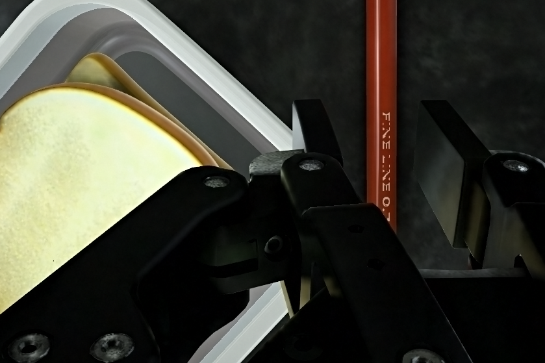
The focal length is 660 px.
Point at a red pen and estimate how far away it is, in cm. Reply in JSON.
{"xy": [378, 30], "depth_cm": 26.2}
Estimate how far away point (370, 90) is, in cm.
26.6
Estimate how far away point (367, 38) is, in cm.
26.6
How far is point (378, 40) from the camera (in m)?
0.262
